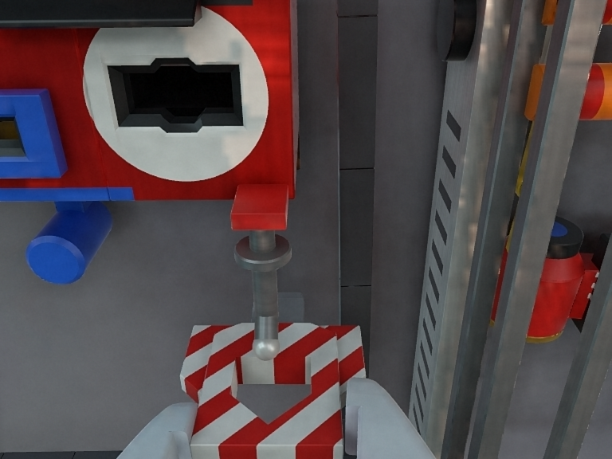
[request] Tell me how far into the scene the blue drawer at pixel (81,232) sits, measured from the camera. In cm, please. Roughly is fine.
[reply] 12 centimeters.
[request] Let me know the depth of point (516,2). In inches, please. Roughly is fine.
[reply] 3 inches.
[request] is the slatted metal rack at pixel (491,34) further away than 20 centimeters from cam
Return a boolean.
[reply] False
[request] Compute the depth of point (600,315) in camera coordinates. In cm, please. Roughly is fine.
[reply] 8 centimeters.
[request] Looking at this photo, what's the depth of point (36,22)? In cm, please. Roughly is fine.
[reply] 7 centimeters.
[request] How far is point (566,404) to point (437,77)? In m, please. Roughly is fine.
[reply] 0.07 meters.
